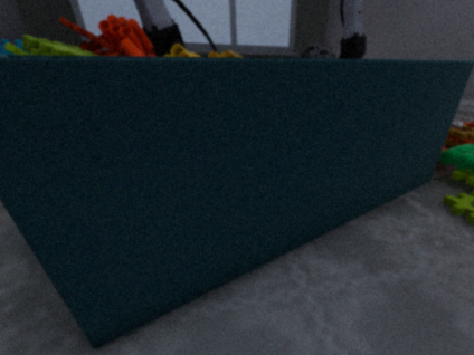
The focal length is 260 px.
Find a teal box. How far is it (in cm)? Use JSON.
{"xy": [290, 157], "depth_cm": 12.0}
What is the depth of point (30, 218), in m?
0.070
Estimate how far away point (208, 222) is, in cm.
10.8
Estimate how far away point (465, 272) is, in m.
0.141
